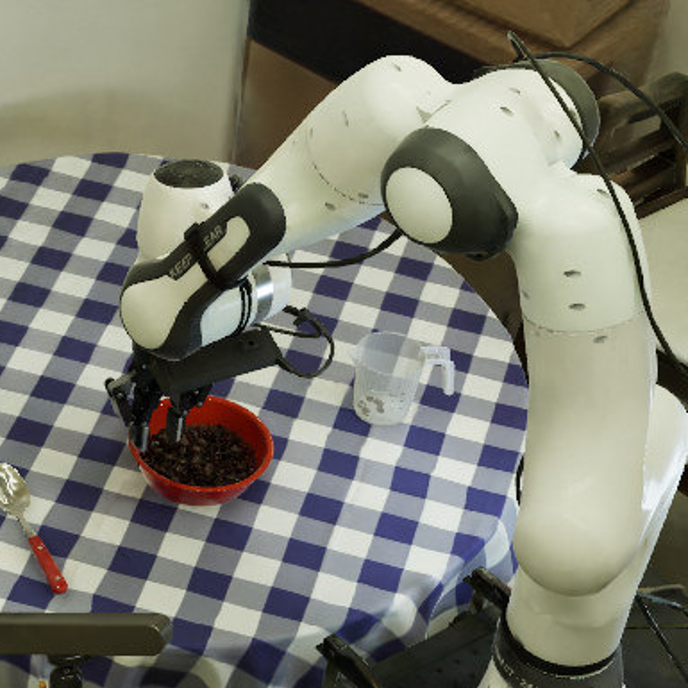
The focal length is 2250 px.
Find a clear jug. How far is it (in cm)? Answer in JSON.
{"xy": [399, 370], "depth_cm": 267.8}
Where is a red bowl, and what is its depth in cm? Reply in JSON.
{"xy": [227, 417], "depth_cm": 257.8}
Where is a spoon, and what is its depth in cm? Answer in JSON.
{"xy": [16, 503], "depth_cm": 249.2}
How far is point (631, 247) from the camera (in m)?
1.849
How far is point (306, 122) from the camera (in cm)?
199.8
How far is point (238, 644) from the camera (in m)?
2.370
